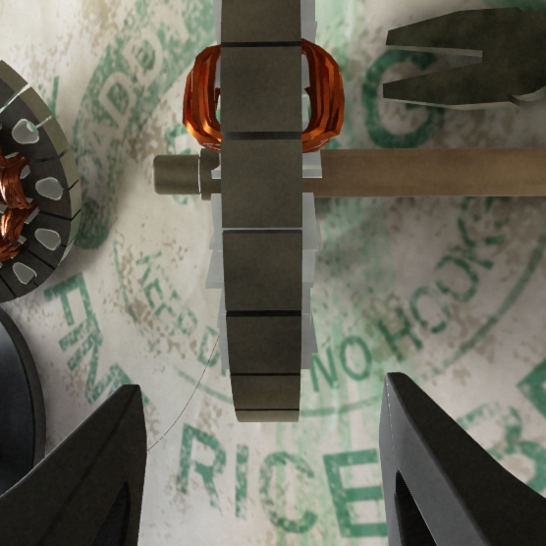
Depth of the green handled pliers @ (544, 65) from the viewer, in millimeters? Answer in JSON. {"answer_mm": 188}
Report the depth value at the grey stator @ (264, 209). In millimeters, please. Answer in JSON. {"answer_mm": 125}
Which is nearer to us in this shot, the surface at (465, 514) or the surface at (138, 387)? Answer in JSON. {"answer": "surface at (465, 514)"}
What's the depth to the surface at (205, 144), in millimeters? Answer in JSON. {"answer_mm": 147}
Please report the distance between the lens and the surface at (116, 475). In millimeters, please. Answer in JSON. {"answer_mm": 96}
